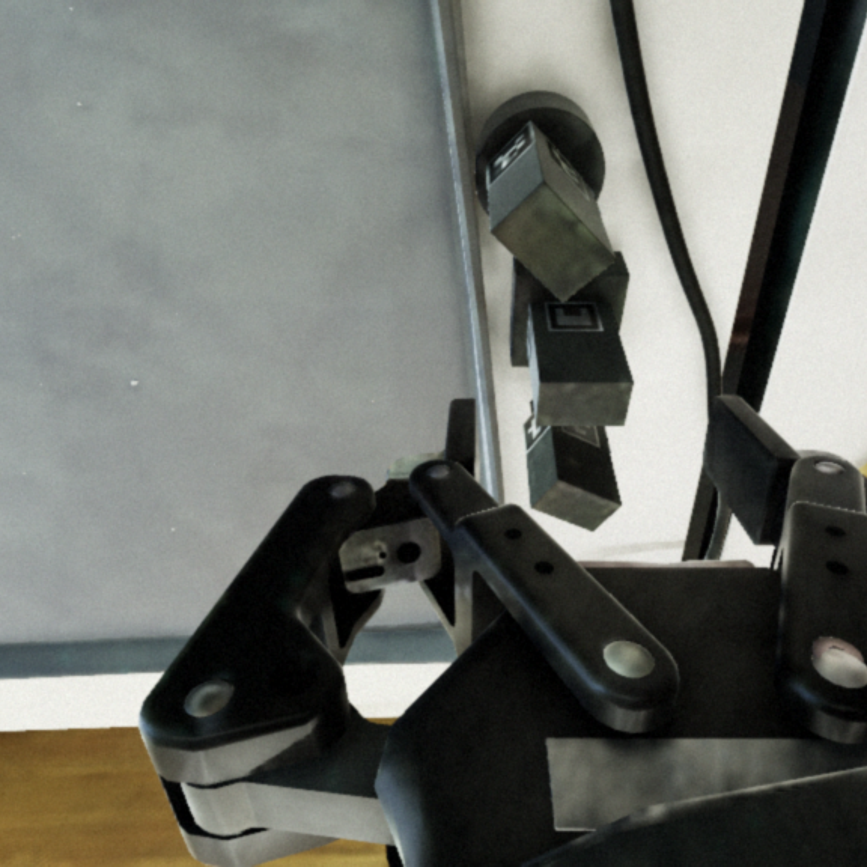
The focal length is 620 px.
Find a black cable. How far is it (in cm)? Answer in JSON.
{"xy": [714, 363], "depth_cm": 26.4}
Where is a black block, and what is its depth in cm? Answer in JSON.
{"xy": [535, 215], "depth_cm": 15.9}
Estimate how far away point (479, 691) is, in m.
0.077
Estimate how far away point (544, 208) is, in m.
0.158
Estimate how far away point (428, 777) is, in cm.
6.7
